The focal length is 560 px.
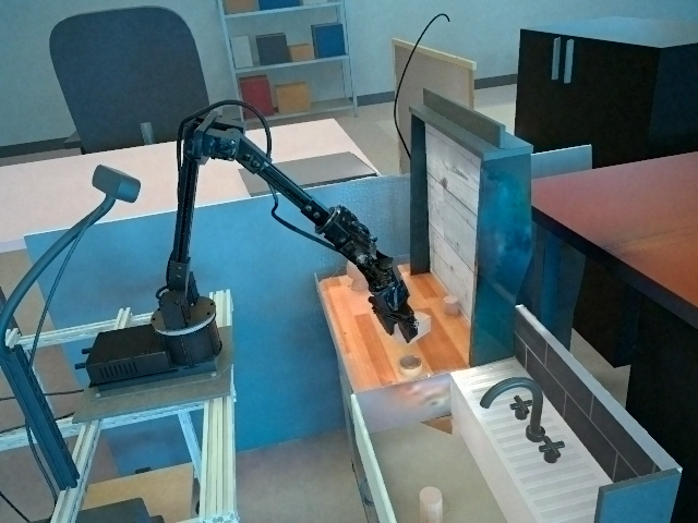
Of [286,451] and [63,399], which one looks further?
[63,399]

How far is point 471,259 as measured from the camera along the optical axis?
96.6 centimetres

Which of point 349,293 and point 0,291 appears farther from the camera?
point 0,291

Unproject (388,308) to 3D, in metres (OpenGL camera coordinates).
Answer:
(0.062, -0.073, -0.863)

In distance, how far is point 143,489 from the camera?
4.054 feet

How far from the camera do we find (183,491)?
1219 millimetres

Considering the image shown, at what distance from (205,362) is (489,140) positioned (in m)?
0.537

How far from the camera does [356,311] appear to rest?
1.118 m

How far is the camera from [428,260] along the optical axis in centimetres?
121.6

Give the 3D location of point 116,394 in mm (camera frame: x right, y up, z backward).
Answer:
(-350, -201, -838)

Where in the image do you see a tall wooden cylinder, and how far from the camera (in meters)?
(426, 499), 0.708 meters

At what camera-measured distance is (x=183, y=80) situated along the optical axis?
1895 mm

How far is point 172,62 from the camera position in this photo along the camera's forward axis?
6.091ft

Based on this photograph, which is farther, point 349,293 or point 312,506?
point 312,506

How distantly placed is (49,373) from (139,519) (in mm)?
1325

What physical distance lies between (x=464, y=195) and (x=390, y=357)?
307 mm

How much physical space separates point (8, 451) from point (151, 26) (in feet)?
4.482

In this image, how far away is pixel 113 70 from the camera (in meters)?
1.832
